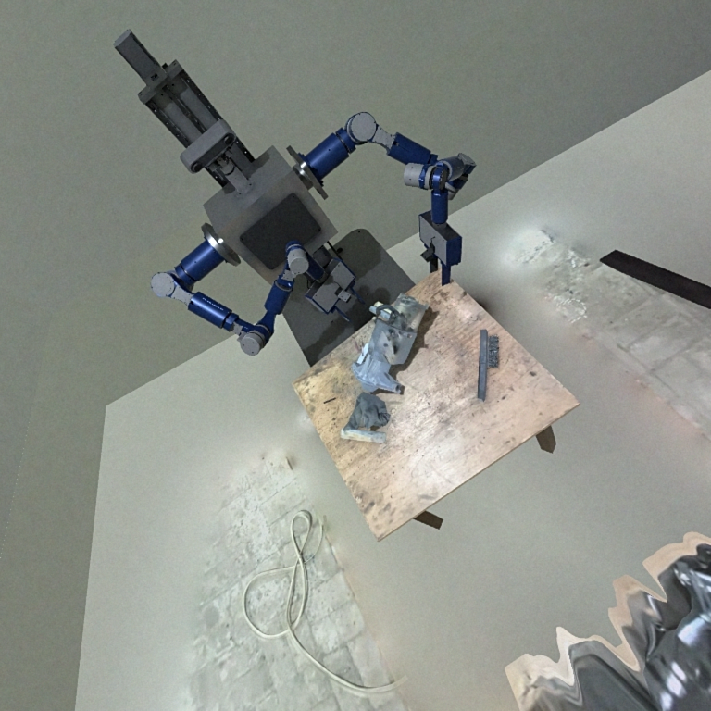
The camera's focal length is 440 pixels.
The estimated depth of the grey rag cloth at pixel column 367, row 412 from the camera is 1.35 metres.
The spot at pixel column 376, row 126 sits 1.23 metres from the camera.
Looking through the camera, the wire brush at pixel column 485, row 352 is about 1.27 metres away.
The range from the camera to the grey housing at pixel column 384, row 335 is 1.28 metres.
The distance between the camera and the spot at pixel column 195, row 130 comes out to 1.29 metres.
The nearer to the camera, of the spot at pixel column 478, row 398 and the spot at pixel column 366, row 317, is the spot at pixel column 478, row 398.
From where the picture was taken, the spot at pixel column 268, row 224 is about 1.28 metres away.
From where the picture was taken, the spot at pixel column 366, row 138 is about 1.23 metres away.
